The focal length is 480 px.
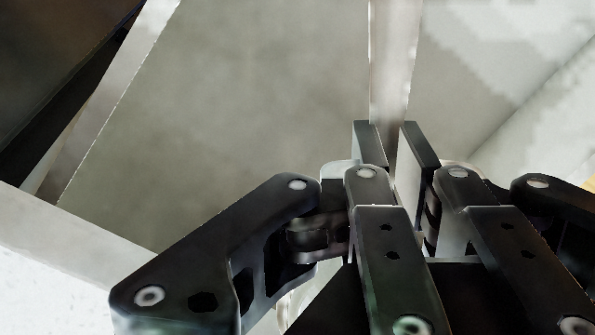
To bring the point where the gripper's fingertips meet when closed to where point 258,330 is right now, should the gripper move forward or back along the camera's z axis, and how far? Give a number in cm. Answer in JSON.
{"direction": "forward", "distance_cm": 8.6}

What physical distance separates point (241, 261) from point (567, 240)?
0.270 feet

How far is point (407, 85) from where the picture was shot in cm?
15.5

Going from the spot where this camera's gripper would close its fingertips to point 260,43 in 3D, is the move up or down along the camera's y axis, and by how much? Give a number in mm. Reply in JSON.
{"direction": "up", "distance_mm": 75}

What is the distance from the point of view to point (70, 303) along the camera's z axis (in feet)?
0.710

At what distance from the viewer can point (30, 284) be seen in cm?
20.9

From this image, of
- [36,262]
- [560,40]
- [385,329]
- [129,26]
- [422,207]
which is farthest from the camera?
[129,26]

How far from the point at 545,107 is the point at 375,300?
0.312 m

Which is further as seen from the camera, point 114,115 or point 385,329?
point 114,115

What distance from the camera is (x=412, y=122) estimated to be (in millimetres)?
163

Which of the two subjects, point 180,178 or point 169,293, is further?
point 180,178

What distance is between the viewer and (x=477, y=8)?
12.56 inches

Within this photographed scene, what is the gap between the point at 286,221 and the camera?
0.113 m

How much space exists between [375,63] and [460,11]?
0.652ft

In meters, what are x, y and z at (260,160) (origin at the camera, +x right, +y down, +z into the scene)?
(-0.028, -0.005, 0.365)

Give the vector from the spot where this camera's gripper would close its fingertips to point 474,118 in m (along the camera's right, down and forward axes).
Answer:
(0.103, -0.029, 0.189)

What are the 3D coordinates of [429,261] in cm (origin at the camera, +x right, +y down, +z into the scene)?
(2.7, 1.9, 9.9)

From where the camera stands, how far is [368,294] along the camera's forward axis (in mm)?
81

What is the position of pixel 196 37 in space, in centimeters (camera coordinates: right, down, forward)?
(-6.6, -8.5, 31.5)

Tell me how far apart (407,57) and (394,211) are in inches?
2.69

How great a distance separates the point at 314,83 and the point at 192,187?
0.124 meters

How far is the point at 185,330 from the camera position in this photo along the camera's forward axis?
0.080 metres

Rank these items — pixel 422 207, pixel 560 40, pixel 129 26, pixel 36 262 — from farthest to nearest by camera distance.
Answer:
pixel 129 26 → pixel 560 40 → pixel 36 262 → pixel 422 207

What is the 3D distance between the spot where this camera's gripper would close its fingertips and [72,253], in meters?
0.147

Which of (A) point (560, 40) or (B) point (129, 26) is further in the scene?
(B) point (129, 26)

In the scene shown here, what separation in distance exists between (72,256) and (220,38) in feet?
0.550

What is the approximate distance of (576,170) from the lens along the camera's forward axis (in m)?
0.291
